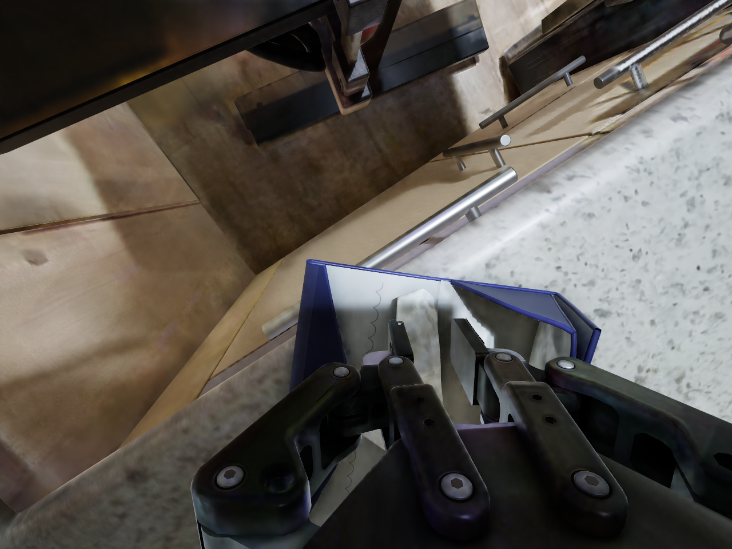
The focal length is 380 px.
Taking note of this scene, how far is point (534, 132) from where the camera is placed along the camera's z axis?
18.51 inches

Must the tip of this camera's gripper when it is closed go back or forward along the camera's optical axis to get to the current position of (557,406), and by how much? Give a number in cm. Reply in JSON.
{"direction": "back", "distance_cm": 8.0}

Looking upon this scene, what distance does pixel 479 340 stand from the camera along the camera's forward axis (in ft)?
0.478

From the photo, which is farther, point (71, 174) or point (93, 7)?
point (71, 174)

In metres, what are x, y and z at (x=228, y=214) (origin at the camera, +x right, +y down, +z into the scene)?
(-0.370, -0.162, 1.010)

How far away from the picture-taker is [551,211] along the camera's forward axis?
18.2cm

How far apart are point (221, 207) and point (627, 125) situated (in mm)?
972

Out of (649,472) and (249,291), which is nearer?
(649,472)

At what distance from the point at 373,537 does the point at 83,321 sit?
421mm

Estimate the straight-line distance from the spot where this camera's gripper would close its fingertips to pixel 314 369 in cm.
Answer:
5.6

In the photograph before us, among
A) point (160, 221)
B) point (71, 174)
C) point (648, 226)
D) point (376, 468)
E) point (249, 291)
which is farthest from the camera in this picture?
point (249, 291)

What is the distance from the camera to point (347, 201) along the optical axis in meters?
1.029

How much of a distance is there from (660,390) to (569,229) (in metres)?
0.113

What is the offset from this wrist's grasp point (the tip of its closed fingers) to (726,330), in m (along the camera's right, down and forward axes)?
(0.170, 0.001, 0.032)

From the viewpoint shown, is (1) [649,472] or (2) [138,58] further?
(2) [138,58]

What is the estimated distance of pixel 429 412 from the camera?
9.1 cm

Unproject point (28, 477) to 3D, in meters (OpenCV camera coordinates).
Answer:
(-0.233, 0.141, 0.260)

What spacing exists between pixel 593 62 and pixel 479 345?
0.793 meters

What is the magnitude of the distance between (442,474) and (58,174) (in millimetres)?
587

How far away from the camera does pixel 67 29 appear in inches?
6.15

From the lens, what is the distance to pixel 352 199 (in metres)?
1.029

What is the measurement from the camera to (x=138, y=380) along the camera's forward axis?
39.8 centimetres

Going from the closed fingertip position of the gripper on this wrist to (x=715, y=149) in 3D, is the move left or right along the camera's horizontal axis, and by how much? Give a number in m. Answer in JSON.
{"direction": "right", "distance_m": 0.141}

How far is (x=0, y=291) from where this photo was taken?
1.046 ft

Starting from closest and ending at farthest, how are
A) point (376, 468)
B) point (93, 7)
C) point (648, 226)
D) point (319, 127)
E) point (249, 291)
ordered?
point (376, 468) < point (93, 7) < point (648, 226) < point (249, 291) < point (319, 127)

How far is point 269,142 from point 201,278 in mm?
403

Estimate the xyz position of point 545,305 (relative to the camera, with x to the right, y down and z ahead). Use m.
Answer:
(0.080, 0.014, 0.168)
